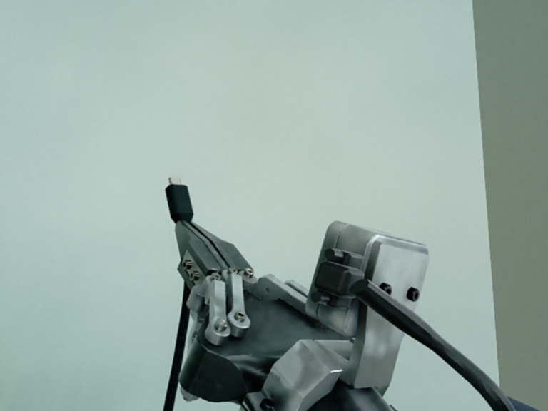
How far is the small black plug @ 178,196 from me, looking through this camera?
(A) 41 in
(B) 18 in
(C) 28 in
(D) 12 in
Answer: D
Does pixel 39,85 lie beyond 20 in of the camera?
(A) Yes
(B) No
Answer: B
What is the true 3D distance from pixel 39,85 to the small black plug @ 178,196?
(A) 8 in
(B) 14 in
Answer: A
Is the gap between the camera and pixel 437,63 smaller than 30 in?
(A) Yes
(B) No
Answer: A
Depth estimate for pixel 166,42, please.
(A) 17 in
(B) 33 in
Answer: A
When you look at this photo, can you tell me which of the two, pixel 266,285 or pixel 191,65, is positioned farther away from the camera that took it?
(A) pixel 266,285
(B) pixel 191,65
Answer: B
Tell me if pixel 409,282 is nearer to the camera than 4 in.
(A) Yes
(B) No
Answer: B
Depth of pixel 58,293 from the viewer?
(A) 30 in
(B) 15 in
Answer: B
